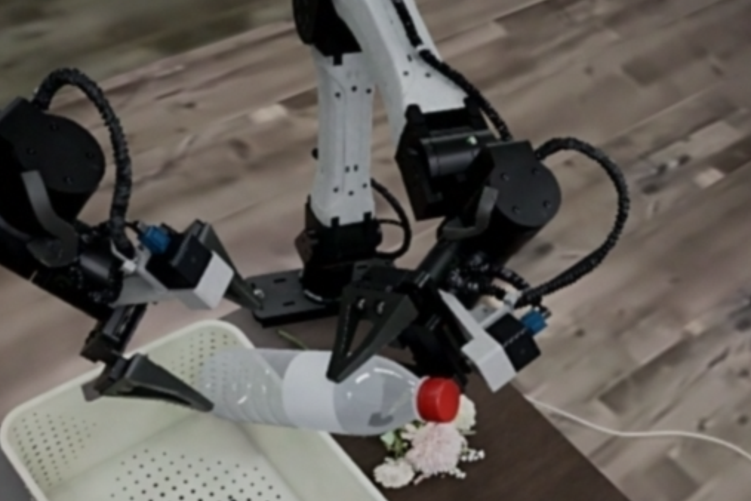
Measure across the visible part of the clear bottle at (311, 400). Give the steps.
Actual size ~ 6.0 cm
Edge pixels: (309, 429), (316, 351)
Apparent size = sqrt((316 - 309)**2 + (429 - 351)**2) = 78 px
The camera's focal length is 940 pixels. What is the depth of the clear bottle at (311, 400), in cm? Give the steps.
Depth = focal length * actual size / apparent size = 940 * 6.0 / 78 = 72.3 cm
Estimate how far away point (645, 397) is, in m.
2.185
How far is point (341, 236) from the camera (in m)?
1.061
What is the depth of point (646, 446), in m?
2.102
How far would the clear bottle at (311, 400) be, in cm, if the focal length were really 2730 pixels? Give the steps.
Depth = focal length * actual size / apparent size = 2730 * 6.0 / 78 = 210.0 cm
